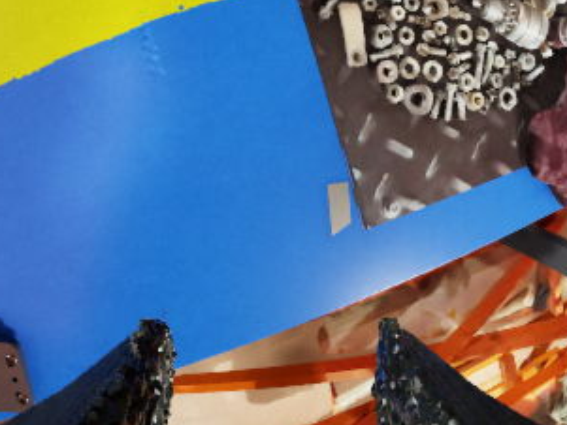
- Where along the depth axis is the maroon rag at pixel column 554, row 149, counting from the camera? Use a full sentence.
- Along the camera's viewing axis, the maroon rag at pixel column 554, row 149 is 33.4 cm out.
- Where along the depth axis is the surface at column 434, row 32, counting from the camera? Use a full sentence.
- Along the camera's viewing axis, the surface at column 434, row 32 is 30.7 cm out.
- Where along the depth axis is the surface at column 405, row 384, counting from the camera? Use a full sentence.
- Along the camera's viewing axis, the surface at column 405, row 384 is 7.5 cm out.
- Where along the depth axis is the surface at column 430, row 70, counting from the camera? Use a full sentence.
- Along the camera's viewing axis, the surface at column 430, row 70 is 32.4 cm out.
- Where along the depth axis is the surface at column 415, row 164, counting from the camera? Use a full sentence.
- Along the camera's viewing axis, the surface at column 415, row 164 is 34.0 cm out.
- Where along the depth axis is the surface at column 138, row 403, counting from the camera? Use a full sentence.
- Along the camera's viewing axis, the surface at column 138, row 403 is 7.3 cm out.
